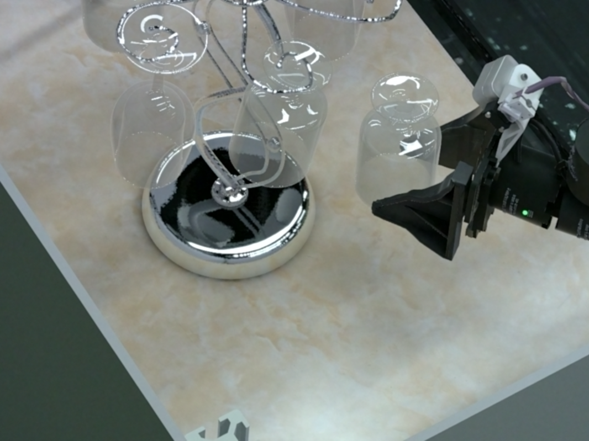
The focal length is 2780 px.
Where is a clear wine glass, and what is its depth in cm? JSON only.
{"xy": [391, 158], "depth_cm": 227.2}
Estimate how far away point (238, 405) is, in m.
2.37
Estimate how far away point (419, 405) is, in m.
2.38
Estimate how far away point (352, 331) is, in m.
2.42
